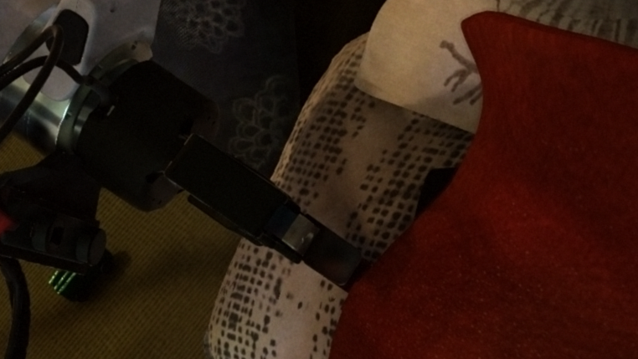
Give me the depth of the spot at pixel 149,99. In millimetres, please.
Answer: 651
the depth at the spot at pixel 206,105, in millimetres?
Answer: 664
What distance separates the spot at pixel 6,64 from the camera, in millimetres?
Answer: 623
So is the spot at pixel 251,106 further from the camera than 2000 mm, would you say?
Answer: Nope.
